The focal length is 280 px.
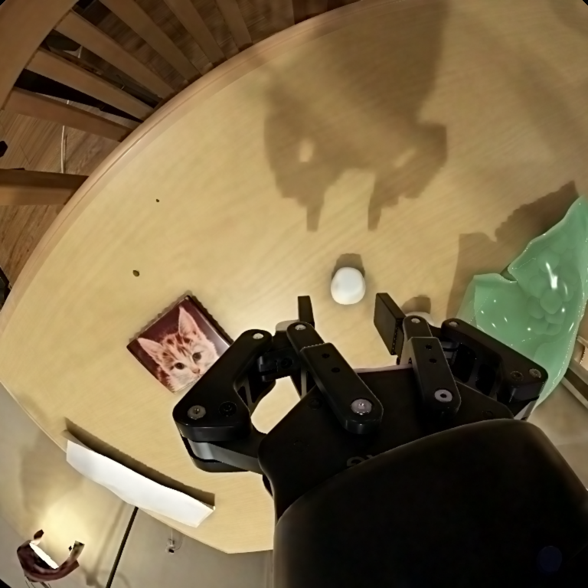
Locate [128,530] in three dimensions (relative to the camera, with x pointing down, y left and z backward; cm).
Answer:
(135.6, 94.9, -101.9)

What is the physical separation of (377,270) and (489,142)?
0.166 m

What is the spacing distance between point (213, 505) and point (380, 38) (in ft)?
2.189

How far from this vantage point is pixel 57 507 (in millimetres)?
863

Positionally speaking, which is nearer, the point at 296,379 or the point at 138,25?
the point at 296,379

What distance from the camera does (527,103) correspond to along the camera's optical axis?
17.0cm

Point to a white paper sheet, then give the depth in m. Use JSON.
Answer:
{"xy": [191, 514], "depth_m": 0.388}

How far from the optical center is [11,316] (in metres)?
0.250

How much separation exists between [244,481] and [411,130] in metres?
0.473

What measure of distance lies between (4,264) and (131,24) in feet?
5.419

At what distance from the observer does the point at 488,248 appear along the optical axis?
22.8 centimetres

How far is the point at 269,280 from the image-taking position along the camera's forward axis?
23.8 cm

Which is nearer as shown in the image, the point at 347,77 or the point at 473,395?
the point at 473,395

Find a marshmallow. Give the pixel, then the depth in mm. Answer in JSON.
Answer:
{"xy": [353, 283], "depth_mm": 216}

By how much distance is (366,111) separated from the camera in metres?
0.186

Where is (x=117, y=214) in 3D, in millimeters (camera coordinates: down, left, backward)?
(-71, 157, -212)

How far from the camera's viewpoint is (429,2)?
138mm

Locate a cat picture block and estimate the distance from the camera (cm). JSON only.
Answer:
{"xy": [187, 328], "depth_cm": 24.5}

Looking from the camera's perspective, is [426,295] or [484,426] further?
[426,295]

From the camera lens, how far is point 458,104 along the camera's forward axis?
0.179 metres
